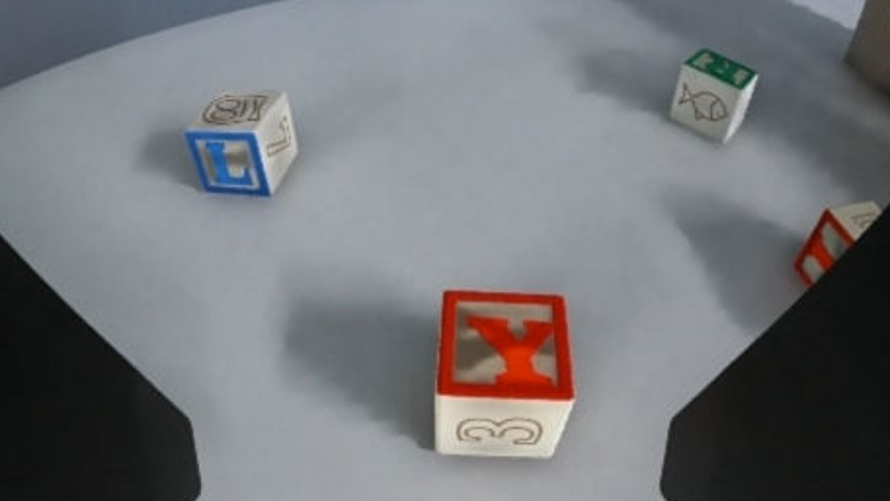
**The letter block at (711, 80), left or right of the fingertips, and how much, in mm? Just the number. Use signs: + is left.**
-123

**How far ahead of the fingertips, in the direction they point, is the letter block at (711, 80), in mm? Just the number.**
165

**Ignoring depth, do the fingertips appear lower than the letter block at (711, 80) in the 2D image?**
Yes.

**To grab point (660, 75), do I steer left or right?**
right

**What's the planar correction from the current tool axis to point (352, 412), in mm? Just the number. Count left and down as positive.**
(21, 24)

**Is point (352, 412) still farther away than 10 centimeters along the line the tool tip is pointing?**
No.

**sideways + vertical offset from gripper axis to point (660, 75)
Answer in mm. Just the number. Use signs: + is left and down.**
(-124, -102)

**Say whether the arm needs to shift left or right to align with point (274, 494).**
left

